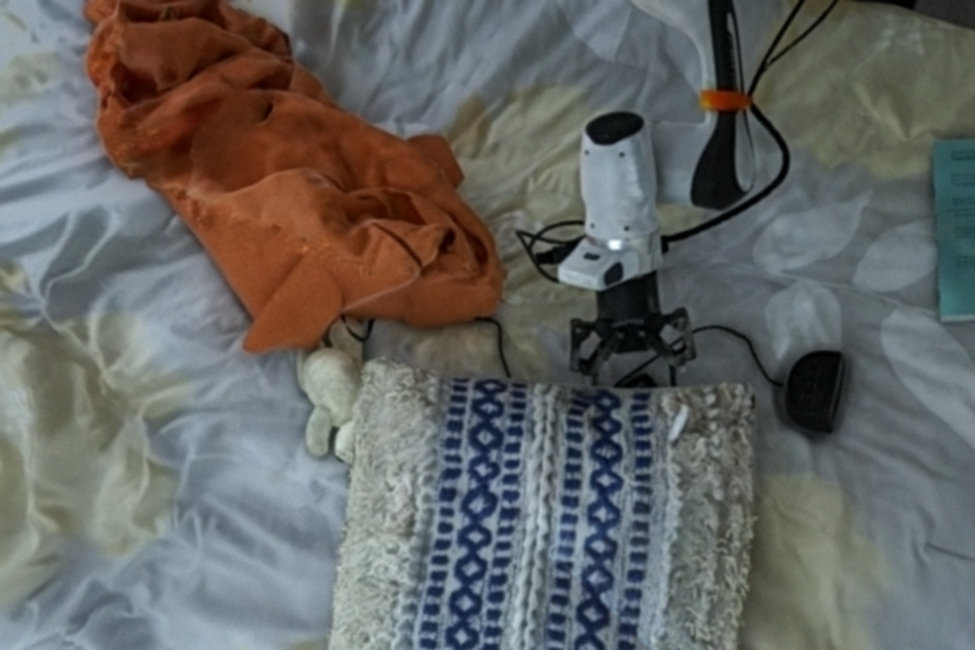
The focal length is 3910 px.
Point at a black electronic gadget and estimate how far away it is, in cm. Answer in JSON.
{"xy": [816, 385], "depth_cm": 467.0}
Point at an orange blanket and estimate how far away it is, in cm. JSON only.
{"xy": [294, 202], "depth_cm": 468.3}
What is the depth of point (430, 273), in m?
4.672
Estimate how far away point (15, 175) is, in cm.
485.0
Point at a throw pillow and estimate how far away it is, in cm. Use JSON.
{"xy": [495, 537], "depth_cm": 451.8}
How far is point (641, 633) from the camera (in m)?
4.477
